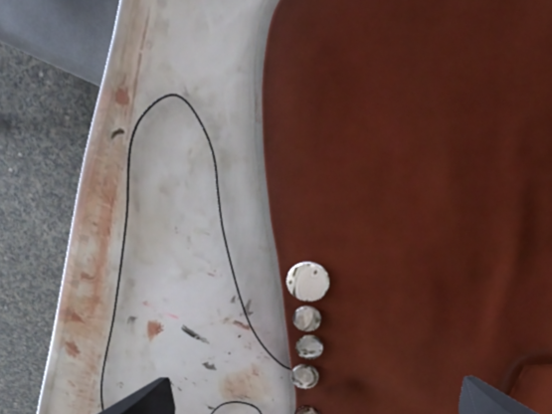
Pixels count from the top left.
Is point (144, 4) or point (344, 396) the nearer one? point (144, 4)
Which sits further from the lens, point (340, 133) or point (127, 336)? point (127, 336)
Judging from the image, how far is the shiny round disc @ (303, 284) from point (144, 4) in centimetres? 12.4 cm
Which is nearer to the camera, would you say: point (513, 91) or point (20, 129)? point (513, 91)
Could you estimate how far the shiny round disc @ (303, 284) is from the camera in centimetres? 15.9 cm
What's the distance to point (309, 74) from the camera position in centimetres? 14.1 cm
